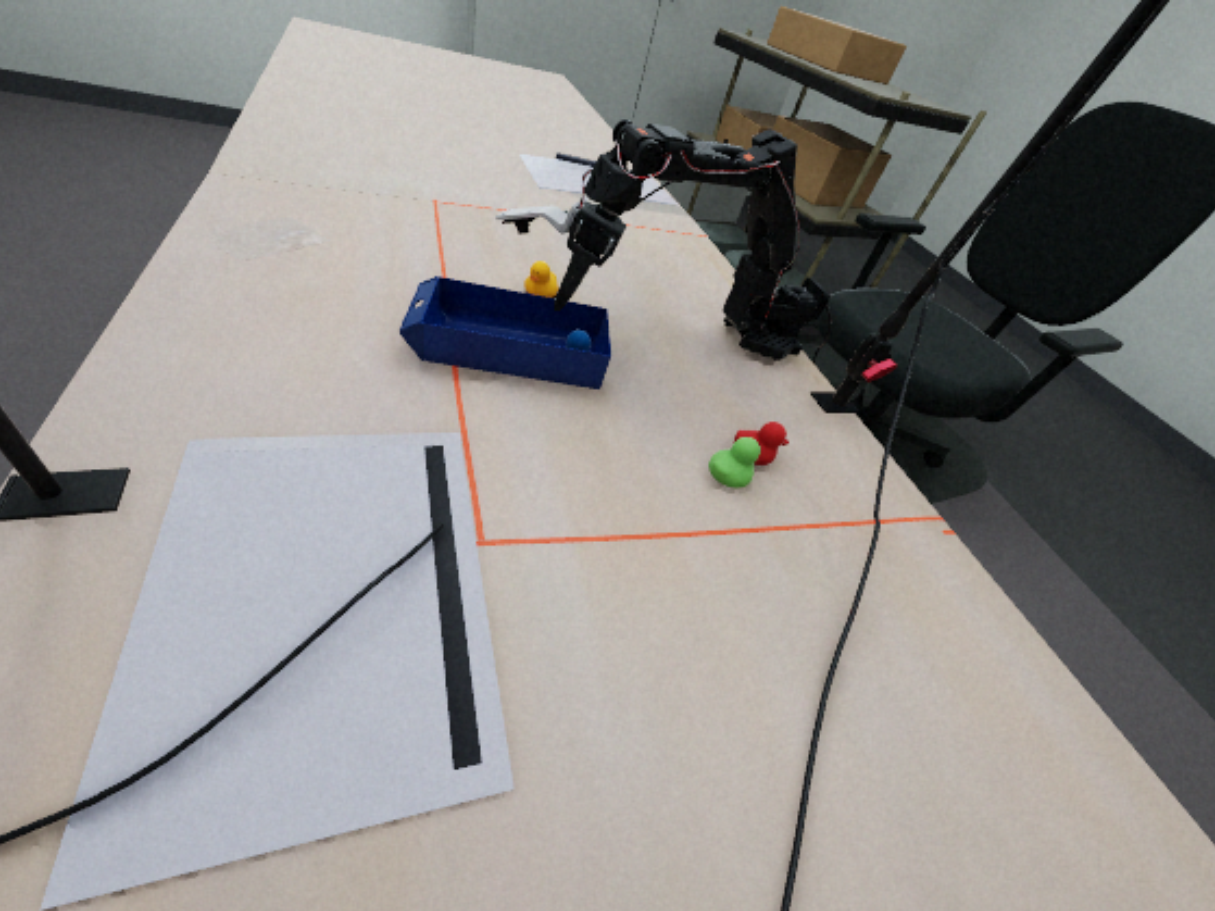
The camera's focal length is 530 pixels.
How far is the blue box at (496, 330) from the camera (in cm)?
55.5
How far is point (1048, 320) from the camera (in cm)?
155.9
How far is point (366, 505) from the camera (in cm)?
41.2
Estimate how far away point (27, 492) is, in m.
0.358
